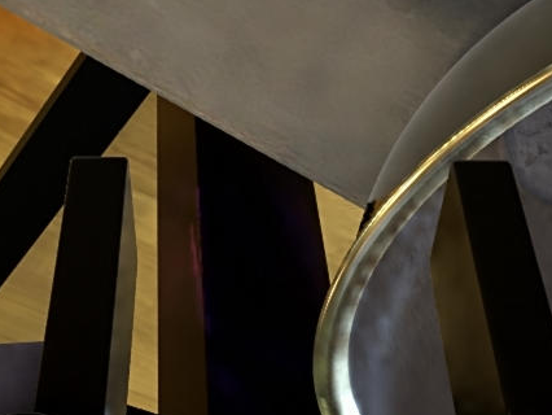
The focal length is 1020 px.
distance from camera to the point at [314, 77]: 268 millimeters
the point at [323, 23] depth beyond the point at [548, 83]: 83 millimeters
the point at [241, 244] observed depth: 622 millimeters
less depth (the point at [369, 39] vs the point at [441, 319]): the point at [441, 319]
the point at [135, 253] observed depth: 137 millimeters
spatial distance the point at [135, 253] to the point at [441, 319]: 41 millimeters
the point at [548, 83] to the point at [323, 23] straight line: 93 millimeters
